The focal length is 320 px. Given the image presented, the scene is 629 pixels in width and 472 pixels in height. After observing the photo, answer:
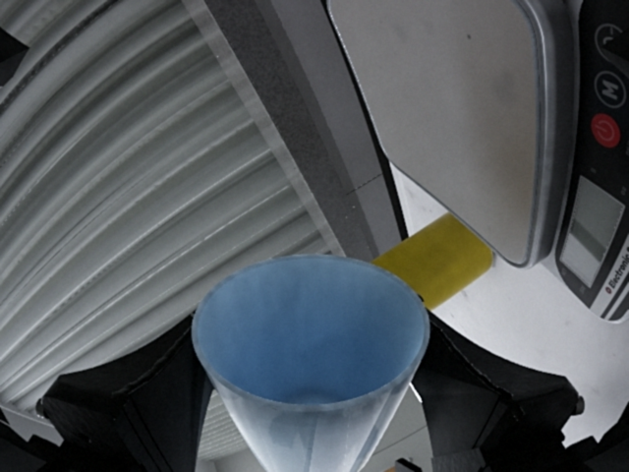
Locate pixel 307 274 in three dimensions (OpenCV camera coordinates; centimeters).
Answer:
(-0.3, 1.6, 13.4)

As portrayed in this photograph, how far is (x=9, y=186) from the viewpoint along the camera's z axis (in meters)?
0.663

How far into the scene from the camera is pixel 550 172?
0.088 metres

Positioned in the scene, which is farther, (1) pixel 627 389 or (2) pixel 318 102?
(2) pixel 318 102

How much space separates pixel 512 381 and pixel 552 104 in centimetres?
7.7

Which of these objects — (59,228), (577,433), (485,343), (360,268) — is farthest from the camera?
(59,228)

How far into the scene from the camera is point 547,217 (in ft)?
0.341

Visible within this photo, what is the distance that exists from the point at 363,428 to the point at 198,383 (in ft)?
0.173

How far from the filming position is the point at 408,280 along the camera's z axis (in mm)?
227

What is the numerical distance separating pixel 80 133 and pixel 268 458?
91.8 cm

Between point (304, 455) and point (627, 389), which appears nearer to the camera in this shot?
point (304, 455)

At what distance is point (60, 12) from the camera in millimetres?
492

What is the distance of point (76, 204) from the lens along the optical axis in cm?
84.0

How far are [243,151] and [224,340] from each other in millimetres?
906

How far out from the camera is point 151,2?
1.868 ft

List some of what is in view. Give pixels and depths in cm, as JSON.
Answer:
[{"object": "light blue cup", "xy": [297, 380], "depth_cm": 15.2}]

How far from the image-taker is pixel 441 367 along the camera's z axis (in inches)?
3.25

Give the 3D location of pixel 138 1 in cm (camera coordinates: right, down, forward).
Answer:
(-42.6, -56.7, 54.5)
